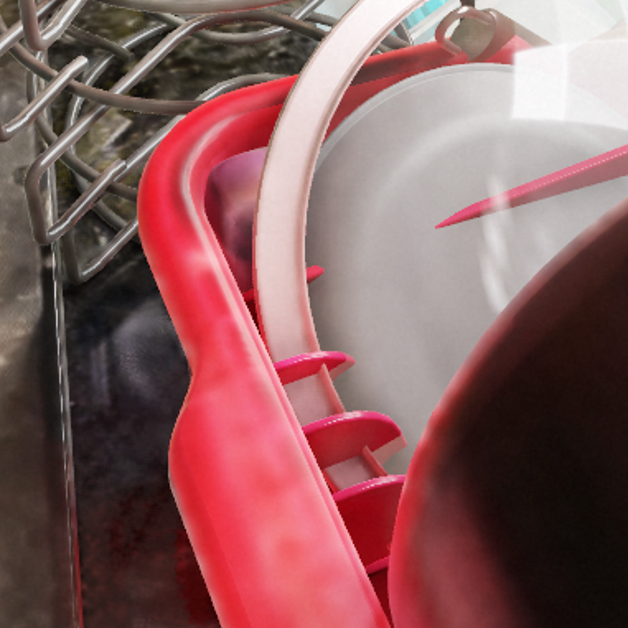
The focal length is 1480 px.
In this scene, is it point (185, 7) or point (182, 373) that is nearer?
point (185, 7)

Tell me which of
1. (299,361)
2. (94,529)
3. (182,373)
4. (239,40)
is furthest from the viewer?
(239,40)

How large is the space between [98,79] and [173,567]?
0.791ft

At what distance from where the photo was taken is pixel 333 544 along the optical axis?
0.359 meters

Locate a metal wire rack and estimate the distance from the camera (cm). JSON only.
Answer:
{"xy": [5, 37], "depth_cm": 45.4}

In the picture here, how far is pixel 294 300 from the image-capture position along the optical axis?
1.366 ft

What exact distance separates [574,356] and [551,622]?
0.050 meters

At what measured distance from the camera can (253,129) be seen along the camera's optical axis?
45.5 centimetres

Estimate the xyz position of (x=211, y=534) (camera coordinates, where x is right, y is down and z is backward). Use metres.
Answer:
(-0.025, 0.054, -0.363)

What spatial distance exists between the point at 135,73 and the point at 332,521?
20.8 cm

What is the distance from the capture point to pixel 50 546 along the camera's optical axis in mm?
469

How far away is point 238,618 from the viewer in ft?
1.149

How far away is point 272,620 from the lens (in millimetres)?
346

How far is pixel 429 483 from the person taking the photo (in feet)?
1.022

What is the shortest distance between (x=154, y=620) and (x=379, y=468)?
104 millimetres

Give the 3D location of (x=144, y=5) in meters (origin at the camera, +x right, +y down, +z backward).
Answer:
(-0.053, -0.096, -0.456)

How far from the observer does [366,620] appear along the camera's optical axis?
34.6 cm

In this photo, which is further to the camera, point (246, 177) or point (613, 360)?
point (246, 177)
